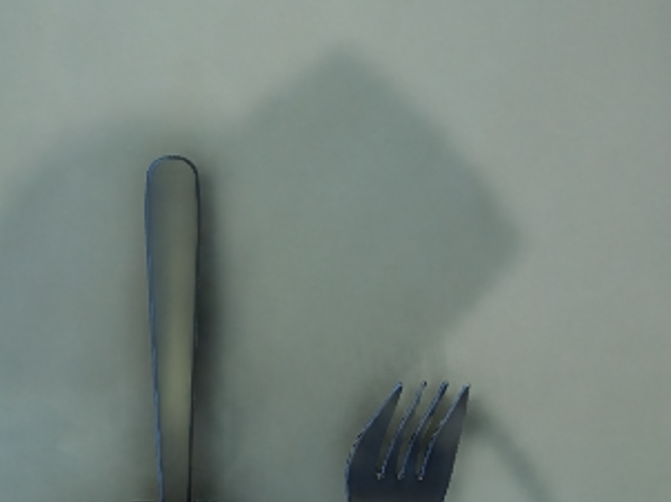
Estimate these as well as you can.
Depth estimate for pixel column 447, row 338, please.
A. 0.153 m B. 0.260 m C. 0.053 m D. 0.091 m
A
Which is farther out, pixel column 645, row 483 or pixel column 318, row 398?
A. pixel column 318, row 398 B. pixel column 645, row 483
B
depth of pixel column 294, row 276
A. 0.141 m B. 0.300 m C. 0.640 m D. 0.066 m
A
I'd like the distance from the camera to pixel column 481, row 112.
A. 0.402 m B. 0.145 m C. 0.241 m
B
